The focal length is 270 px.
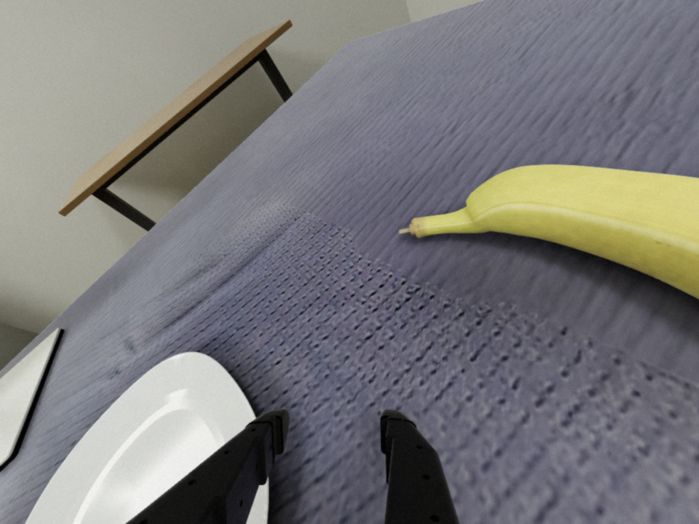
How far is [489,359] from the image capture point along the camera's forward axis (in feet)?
0.463

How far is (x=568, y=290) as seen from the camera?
0.143 meters

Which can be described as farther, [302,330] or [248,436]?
[302,330]

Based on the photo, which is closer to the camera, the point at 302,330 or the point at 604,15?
the point at 302,330

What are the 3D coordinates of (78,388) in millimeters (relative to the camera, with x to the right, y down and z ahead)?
(-303, 142, 305)

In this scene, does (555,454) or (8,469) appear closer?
(555,454)

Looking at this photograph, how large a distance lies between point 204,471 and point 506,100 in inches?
12.91

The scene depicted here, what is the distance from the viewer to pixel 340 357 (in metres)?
0.180

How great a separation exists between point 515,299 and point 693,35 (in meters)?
0.249

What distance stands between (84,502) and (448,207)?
35.1cm

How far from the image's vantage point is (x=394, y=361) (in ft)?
0.533

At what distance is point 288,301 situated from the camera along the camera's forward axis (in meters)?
0.232

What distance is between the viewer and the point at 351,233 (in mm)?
246

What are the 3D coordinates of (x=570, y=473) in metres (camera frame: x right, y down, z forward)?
(0.086, 0.083, 0.107)

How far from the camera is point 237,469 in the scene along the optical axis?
0.063 meters

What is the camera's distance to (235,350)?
0.228 m

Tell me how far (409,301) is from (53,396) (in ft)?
1.419
